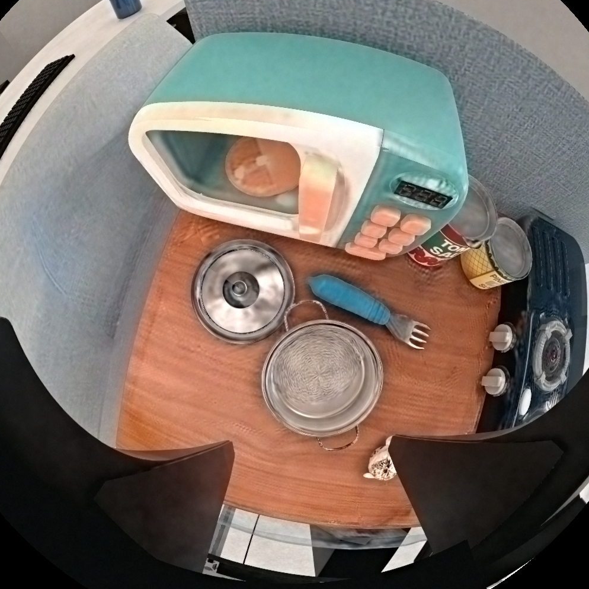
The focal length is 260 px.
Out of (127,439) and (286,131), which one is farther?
(127,439)

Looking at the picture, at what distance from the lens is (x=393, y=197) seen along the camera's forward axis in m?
0.13

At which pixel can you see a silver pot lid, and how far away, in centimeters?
[244,275], 23.8 centimeters

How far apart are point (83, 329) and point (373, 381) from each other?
322 millimetres

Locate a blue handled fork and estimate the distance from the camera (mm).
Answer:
(329, 284), 227 mm

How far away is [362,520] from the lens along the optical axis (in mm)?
209

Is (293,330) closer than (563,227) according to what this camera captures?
Yes

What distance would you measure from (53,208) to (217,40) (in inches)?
8.83

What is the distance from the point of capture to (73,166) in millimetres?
181

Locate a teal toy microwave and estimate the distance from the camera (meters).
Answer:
(265, 142), 0.123 meters

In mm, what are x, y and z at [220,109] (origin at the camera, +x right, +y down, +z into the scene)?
(-35, -86, 98)

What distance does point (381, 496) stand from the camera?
0.702ft

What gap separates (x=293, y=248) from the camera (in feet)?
0.81

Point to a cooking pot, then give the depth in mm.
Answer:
(330, 373), 232 mm

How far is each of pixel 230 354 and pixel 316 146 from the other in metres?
0.19

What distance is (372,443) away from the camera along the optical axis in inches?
8.80

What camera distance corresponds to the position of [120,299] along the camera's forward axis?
0.988 feet

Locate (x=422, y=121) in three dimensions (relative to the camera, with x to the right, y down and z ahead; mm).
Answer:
(64, -83, 98)

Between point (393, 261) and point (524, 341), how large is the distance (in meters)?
0.17

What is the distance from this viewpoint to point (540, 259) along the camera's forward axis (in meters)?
0.21

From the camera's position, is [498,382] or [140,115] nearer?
[140,115]
